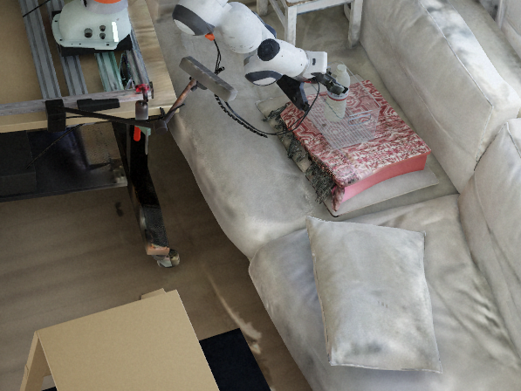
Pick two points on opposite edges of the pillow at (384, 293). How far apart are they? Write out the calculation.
Real size ≈ 31.4 cm
Edges: (319, 301), (427, 288)
Size in the image = √((427 − 319)² + (301 − 288)²) = 109 px
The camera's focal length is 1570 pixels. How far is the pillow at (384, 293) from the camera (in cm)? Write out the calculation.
Depth = focal length × real size / size in the image = 1570 × 31.4 / 109 = 452.3 cm
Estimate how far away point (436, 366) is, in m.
4.30
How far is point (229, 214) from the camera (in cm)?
474.0
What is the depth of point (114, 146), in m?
5.12
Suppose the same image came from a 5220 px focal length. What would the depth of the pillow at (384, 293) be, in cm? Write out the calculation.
Depth = focal length × real size / size in the image = 5220 × 31.4 / 109 = 1503.7 cm
